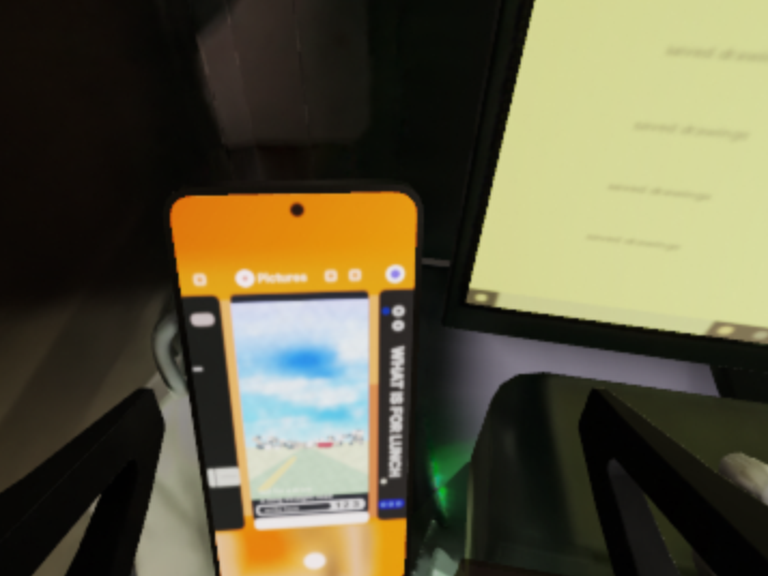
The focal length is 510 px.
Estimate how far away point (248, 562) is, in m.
0.205
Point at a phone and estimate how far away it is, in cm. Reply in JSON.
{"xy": [267, 390], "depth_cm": 17.8}
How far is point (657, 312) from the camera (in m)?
0.195
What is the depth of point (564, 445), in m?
0.178
